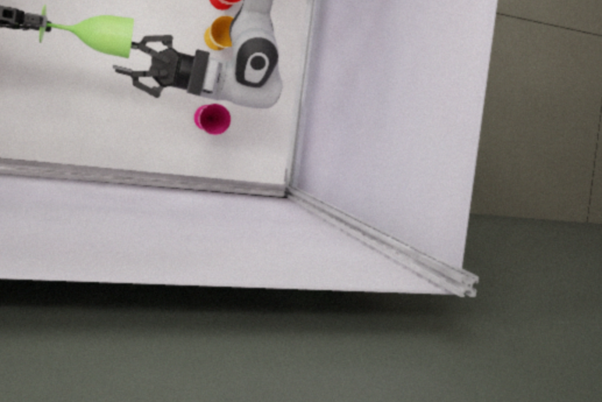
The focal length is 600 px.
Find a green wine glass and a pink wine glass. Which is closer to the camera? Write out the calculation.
Green wine glass: at (114, 41), depth ~ 119.1 cm
Pink wine glass: at (205, 117), depth ~ 170.2 cm
Comparison: 119.1 < 170.2
Closer: green wine glass
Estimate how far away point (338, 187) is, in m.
1.59
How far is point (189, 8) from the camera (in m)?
1.74
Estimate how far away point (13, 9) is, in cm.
109.9
